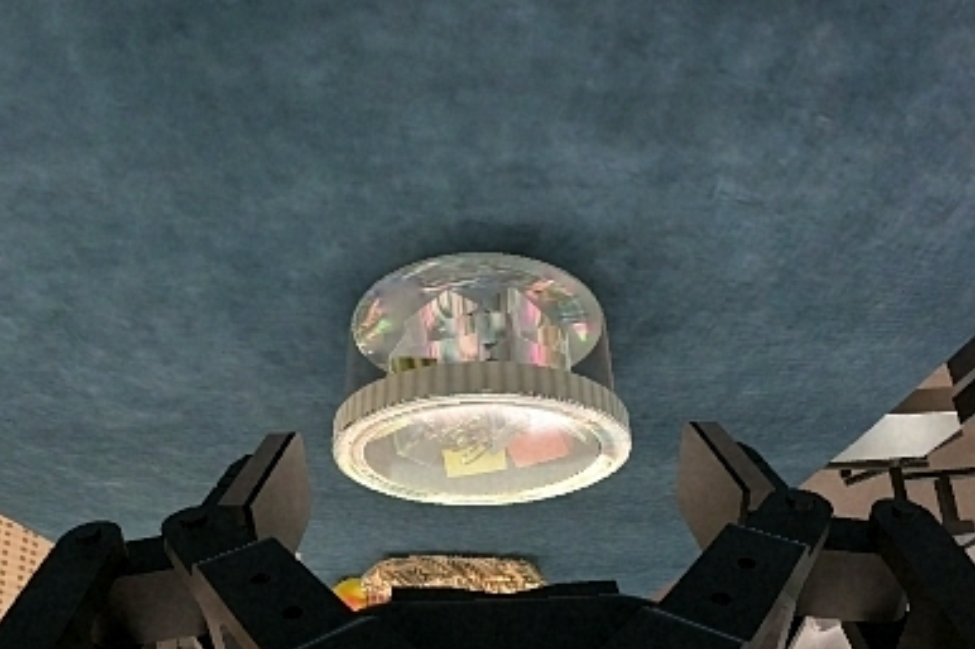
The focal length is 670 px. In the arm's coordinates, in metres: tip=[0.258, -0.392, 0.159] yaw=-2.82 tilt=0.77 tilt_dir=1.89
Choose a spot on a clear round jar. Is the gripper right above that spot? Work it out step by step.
Clear round jar: at (471, 296)
Spot straight below the gripper: (484, 187)
Error right in the image ≈ -0.005 m
Error up in the image ≈ -0.029 m
Image right, in the arm's axes = (cos(yaw), sin(yaw)) = (cos(-2.82), sin(-2.82)) = (-0.949, -0.316)
Image up, in the arm's axes = (-sin(yaw), cos(yaw)) = (0.316, -0.949)
Move = error right × image right + error up × image up = -0.005 × (-0.949, -0.316) + (-0.029) × (0.316, -0.949) = (-0.004, 0.029) m
Target = tip + move = (0.258, -0.392) + (-0.004, 0.029) = (0.254, -0.363) m
Length of the move = √((-0.004)² + 0.029²) = 0.029 m
Lined up (within 0.02 m)? 0.029 ≥ 0.02, so no
